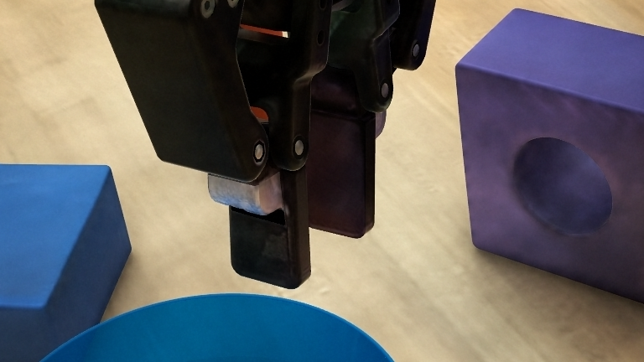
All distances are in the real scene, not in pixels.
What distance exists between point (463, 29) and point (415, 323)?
0.599ft

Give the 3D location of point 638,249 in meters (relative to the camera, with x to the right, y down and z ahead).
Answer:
(0.101, 0.022, 0.490)

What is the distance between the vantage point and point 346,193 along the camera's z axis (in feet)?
1.457

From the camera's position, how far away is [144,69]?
1.193 feet

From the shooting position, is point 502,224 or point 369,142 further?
point 502,224

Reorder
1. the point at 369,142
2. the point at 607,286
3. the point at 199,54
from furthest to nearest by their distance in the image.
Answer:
the point at 607,286 > the point at 369,142 > the point at 199,54

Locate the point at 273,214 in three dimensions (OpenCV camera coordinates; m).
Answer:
(-0.013, 0.009, 0.422)

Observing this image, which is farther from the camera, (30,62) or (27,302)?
(30,62)

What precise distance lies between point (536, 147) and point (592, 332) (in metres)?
0.064

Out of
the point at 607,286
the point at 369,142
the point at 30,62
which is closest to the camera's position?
the point at 369,142

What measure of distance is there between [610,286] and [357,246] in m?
0.092

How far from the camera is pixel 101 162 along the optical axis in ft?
1.996

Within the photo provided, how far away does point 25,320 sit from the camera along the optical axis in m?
0.486

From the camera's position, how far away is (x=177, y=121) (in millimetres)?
373

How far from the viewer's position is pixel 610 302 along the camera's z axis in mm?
507

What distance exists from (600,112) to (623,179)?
2.4 cm

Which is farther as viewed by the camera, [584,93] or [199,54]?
[584,93]

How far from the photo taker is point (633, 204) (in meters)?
0.481

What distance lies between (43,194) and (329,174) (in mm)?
129

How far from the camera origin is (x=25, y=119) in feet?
2.101

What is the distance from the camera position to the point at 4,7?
0.719 meters

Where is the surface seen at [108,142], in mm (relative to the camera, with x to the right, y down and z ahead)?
(-86, -16, 619)

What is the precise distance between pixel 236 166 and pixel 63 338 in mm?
147
